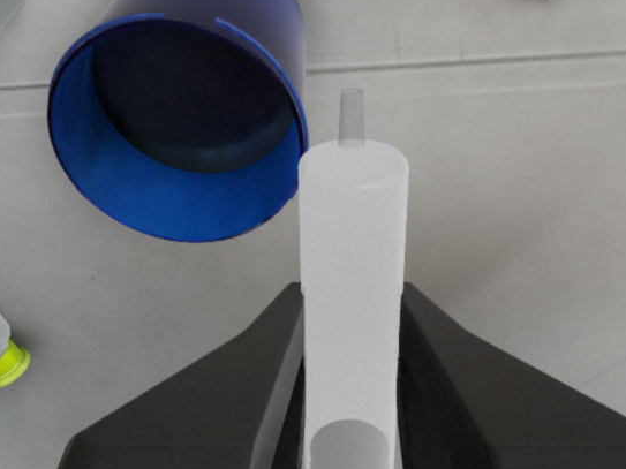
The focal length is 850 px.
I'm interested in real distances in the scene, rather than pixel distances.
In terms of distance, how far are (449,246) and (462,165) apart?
0.031 m

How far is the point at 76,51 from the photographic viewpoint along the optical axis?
6.77 inches

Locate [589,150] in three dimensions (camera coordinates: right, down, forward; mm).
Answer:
(82, -25, 249)

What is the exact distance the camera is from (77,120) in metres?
0.199

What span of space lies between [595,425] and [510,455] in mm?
12

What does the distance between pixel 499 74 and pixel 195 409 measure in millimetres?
169

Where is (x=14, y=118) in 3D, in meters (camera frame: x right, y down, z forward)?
(-0.088, -0.034, 0.251)

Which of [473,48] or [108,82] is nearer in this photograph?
[108,82]

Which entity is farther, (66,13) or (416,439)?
(66,13)

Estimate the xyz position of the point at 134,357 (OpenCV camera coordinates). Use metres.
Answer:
(-0.066, 0.045, 0.312)

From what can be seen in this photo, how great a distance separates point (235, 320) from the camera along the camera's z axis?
0.977 ft

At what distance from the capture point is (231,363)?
0.109 meters

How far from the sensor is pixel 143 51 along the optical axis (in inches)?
7.98

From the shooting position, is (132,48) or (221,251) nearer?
(132,48)

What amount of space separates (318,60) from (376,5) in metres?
0.022

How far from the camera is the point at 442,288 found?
0.285m

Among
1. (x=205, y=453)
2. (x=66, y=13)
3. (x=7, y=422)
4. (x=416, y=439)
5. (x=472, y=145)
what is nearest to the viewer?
(x=205, y=453)

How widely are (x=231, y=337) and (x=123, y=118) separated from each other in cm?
11.2

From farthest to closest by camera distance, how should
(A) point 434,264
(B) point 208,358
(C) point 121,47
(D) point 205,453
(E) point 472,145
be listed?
(A) point 434,264 > (E) point 472,145 > (C) point 121,47 > (B) point 208,358 > (D) point 205,453

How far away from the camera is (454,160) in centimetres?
25.3

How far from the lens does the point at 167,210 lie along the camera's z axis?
209 mm

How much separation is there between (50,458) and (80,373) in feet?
0.182

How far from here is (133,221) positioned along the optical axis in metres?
0.201
